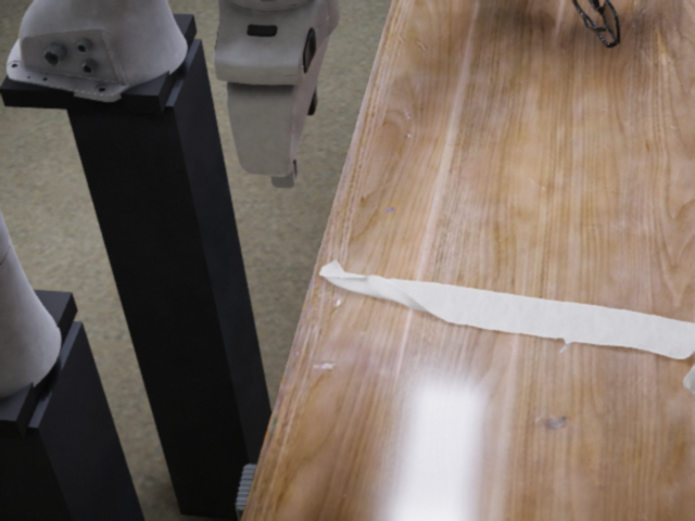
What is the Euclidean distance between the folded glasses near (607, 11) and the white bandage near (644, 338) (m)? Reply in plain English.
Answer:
0.52 m or so.
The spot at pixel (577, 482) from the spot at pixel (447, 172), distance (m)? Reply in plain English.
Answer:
Estimated: 0.44 m.
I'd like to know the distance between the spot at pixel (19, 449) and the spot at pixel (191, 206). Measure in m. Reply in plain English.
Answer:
Best guess: 0.52 m.
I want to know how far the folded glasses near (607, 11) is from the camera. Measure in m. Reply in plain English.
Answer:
About 1.69 m from the camera.
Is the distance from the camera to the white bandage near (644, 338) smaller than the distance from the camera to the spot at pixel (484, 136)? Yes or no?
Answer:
Yes.
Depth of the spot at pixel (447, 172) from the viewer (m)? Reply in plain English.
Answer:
Its depth is about 1.54 m.
